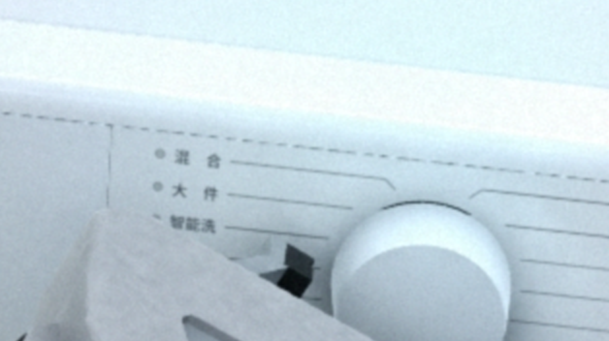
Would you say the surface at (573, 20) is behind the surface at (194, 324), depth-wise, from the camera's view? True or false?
True

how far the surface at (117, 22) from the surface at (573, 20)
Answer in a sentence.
The distance separating the surface at (117, 22) and the surface at (573, 20) is roughly 14.5 cm.

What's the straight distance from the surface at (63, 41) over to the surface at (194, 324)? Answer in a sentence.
In the real scene, the surface at (63, 41) and the surface at (194, 324) are separated by 13.7 cm, point to point.

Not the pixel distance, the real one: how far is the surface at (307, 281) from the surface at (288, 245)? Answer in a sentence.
As the crow flies, the surface at (307, 281) to the surface at (288, 245) is 1.5 cm.

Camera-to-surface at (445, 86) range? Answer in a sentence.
The estimated depth of the surface at (445, 86) from the camera is 52.2 cm.

